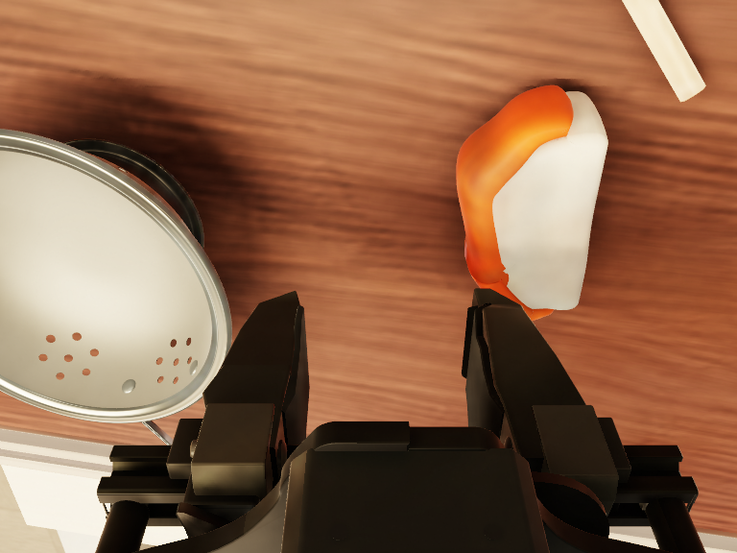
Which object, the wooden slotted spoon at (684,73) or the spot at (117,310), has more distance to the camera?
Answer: the spot at (117,310)
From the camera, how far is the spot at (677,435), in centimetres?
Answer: 23.4 cm
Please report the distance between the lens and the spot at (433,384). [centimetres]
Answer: 23.6 cm
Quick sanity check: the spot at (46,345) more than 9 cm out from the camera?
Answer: yes
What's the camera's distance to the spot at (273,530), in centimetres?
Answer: 9.0 cm
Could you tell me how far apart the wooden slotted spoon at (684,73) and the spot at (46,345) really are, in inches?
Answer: 7.7 in
